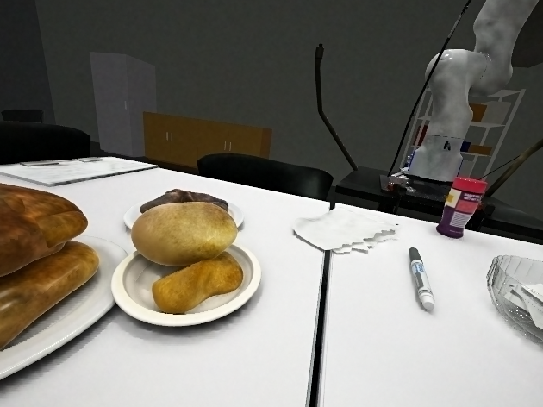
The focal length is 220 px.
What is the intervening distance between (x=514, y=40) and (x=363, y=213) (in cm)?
64.8

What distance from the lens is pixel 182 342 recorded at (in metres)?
0.173

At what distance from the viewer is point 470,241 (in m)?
0.458

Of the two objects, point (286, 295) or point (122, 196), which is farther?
point (122, 196)

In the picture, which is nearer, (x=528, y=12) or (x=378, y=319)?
(x=378, y=319)

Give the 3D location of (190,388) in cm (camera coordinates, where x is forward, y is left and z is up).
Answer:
(14.5, 5.3, -12.1)

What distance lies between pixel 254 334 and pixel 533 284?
32.2 cm

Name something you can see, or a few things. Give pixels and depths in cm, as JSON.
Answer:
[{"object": "white paper", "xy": [358, 229], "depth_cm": 41.3}, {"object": "golden bread", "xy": [190, 222], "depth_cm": 21.9}]

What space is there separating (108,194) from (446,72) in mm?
938

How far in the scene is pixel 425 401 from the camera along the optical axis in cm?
15.6

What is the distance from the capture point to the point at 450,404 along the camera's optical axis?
0.156 metres

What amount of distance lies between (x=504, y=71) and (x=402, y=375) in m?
0.919

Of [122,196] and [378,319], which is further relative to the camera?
[122,196]

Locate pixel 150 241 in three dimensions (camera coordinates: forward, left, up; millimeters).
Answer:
(210, 115, -36)

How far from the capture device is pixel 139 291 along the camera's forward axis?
0.211 m

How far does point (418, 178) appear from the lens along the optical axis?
76.8 centimetres

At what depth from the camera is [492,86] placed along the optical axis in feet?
2.210

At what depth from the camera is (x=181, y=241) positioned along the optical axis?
208 mm
